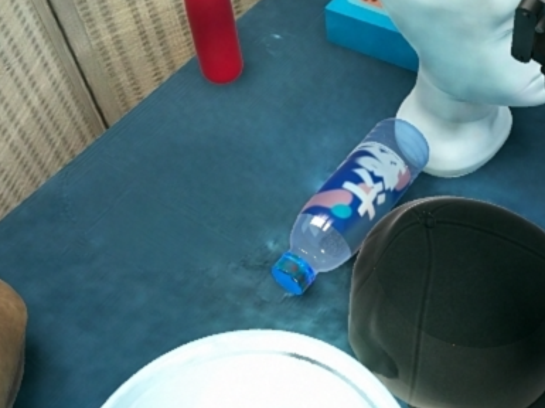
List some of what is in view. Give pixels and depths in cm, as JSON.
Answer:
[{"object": "red bottle", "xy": [213, 13], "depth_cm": 81.3}, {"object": "black cap", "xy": [465, 360], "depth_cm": 52.4}]

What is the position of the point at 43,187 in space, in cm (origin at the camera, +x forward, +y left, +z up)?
(82.1, 26.0, 1.8)

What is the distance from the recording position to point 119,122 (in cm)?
87.4

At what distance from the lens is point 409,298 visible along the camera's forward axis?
53.8 centimetres

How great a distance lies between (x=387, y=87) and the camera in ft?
2.820

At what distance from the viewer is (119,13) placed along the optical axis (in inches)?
42.84

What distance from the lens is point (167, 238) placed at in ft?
2.472

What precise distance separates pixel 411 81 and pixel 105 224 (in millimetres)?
398

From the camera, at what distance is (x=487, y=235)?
553 millimetres

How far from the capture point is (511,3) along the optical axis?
592 millimetres

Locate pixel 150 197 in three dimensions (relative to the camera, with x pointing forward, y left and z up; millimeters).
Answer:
(792, 134, 7)

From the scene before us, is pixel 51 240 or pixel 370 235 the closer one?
pixel 370 235

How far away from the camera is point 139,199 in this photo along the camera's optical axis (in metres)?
0.793

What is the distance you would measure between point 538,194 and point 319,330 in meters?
0.276

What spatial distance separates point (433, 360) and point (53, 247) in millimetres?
431

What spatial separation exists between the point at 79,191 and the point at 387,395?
0.448 m

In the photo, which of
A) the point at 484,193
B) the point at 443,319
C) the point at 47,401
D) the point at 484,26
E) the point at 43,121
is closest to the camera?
the point at 443,319
